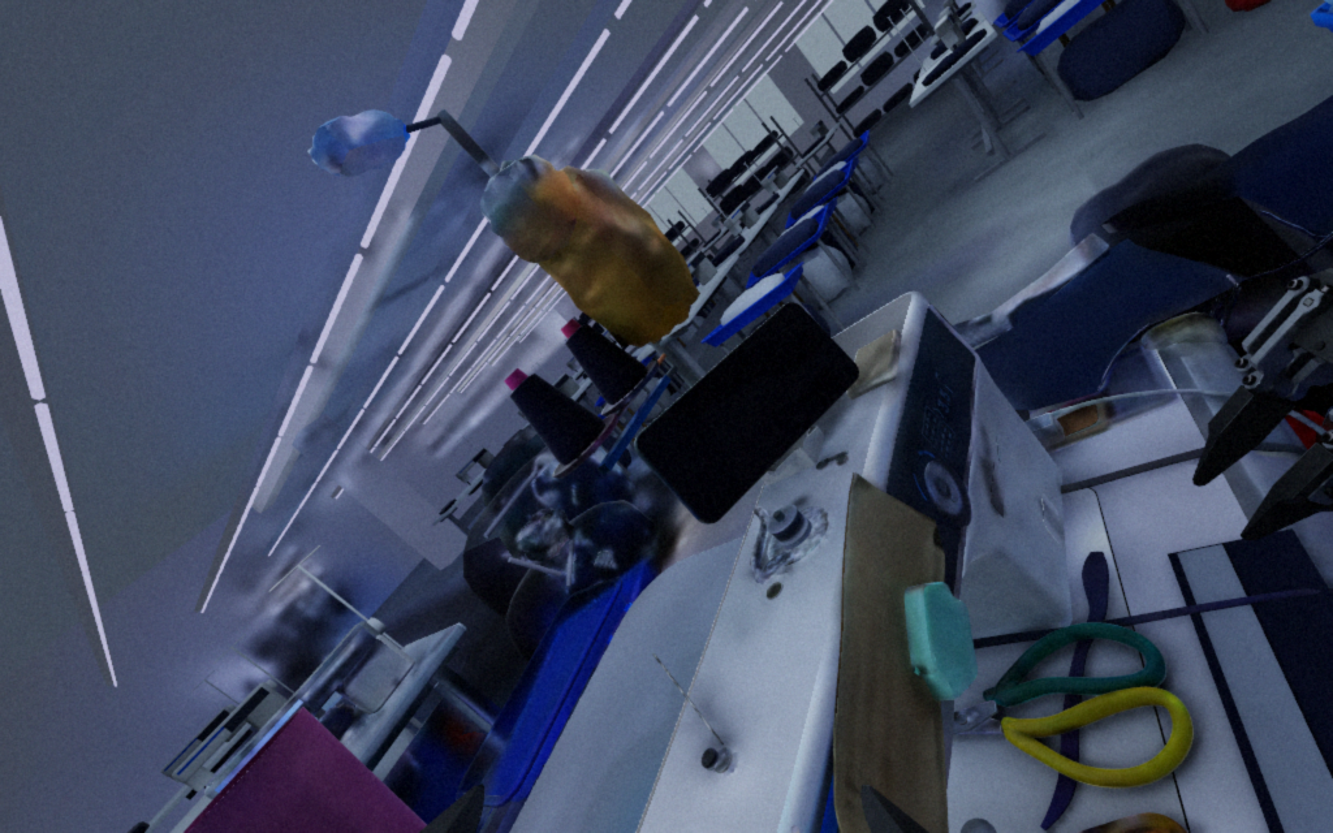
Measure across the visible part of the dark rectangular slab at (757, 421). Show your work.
Real size ≈ 7.4 cm
Edges: (709, 370), (786, 451)
Size in the image = √((786 − 709)² + (451 − 370)²) = 112 px
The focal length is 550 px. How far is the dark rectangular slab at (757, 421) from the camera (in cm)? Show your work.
Depth = focal length × real size ÷ size in the image = 550 × 7.4 ÷ 112 = 36.3 cm
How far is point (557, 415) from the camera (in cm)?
50.7
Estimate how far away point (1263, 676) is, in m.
0.303
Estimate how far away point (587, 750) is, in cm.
77.4
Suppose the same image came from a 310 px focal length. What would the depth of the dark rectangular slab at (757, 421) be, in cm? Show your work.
Depth = focal length × real size ÷ size in the image = 310 × 7.4 ÷ 112 = 20.5 cm
